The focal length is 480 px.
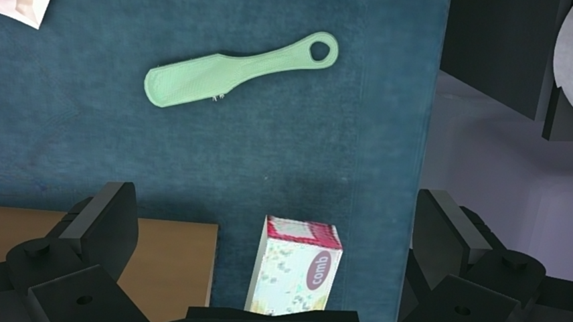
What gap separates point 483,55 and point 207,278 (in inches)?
15.46

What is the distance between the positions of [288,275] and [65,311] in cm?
31.2

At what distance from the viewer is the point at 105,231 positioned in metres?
0.121

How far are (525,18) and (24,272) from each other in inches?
19.30

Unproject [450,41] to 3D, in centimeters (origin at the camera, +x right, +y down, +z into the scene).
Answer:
(21.8, -15.8, 64.5)

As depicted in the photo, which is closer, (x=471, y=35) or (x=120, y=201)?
(x=120, y=201)

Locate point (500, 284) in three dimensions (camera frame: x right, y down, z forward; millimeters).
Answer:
(42, 24, 96)

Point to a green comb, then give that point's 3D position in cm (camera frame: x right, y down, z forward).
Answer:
(165, 83), at (-10.1, -6.5, 39.8)

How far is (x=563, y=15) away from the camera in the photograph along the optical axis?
417 mm

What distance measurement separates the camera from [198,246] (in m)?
0.430

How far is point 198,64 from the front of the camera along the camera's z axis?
397mm

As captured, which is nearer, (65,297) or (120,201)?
(65,297)

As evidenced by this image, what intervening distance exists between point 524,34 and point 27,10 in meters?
0.445

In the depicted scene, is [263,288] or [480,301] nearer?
[480,301]

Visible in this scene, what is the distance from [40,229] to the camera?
1.385ft

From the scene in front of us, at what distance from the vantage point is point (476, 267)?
10.2 cm

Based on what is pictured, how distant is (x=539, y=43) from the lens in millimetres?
443

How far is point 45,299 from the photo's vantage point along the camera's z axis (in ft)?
0.258
